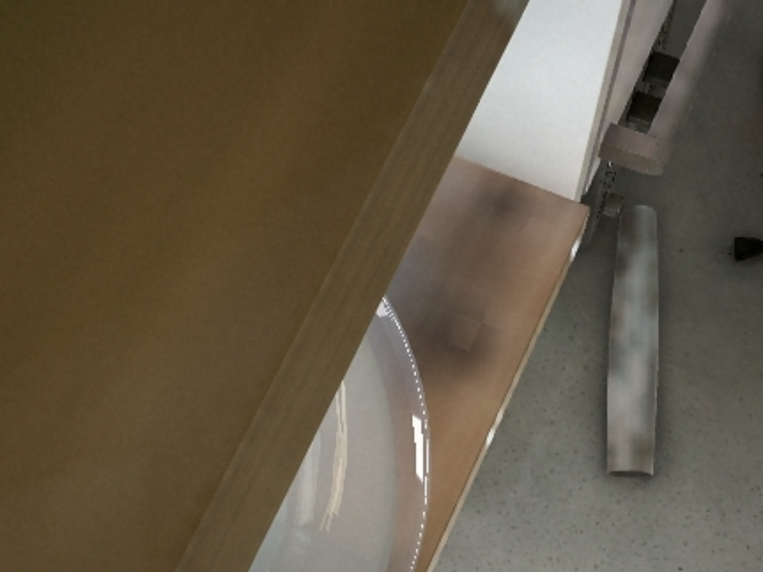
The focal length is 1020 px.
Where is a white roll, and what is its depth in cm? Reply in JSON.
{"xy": [627, 401], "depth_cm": 98.8}
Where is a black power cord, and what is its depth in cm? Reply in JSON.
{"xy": [756, 248], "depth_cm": 104.7}
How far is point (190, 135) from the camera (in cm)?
14.1
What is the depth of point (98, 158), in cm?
14.1
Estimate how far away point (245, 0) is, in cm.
14.8
